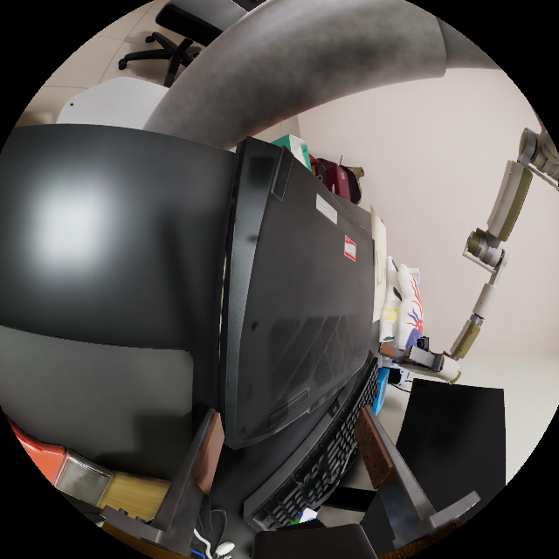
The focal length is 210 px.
> Going 12 cm along the direction the fingers point: short of the black laptop at (290,271) still? Yes or no?
No.
> Which way is pixel (206,194) from the fingertips, left or right, and how far? Give it in cm.
5.5 cm to the left.
> Sideways, where's pixel (224,80) compared to the fingertips? Give it in cm.
6.3 cm to the left.
